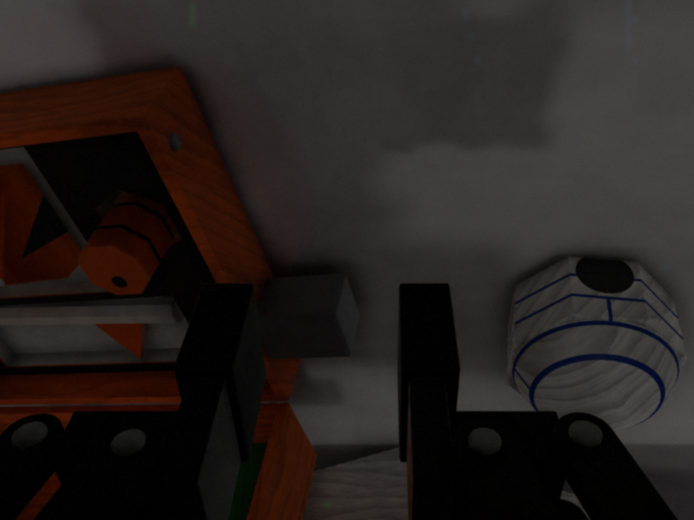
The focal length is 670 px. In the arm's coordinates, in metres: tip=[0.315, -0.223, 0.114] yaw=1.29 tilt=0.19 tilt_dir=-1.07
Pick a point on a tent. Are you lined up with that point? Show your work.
Tent: pixel (10, 237)
Where the gripper would land: (386, 111)
Offset right in the image ≈ -0.082 m
Offset up in the image ≈ -0.027 m
Image right, in the arm's axes = (cos(yaw), sin(yaw)) = (cos(1.29), sin(1.29)) = (0.277, 0.961)
Image up, in the arm's axes = (-sin(yaw), cos(yaw)) = (-0.961, 0.277)
Move = offset right × image right + offset up × image up = -0.082 × (0.277, 0.961) + (-0.027) × (-0.961, 0.277) = (0.003, -0.086) m
Target = tip + move = (0.315, -0.223) + (0.003, -0.086) = (0.318, -0.309) m
Length of the move = √(0.003² + (-0.086)²) = 0.086 m
Lined up (within 0.02 m)? 0.086 ≥ 0.02, so no
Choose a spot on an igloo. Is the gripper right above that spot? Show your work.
Igloo: pixel (592, 310)
Where the gripper would land: (386, 111)
Offset right in the image ≈ 0.048 m
Offset up in the image ≈ -0.034 m
Image right, in the arm's axes = (cos(yaw), sin(yaw)) = (cos(1.29), sin(1.29)) = (0.277, 0.961)
Image up, in the arm's axes = (-sin(yaw), cos(yaw)) = (-0.961, 0.277)
Move = offset right × image right + offset up × image up = 0.048 × (0.277, 0.961) + (-0.034) × (-0.961, 0.277) = (0.046, 0.037) m
Target = tip + move = (0.315, -0.223) + (0.046, 0.037) = (0.361, -0.186) m
Length of the move = √(0.046² + 0.037²) = 0.059 m
Lined up (within 0.02 m)? 0.059 ≥ 0.02, so no
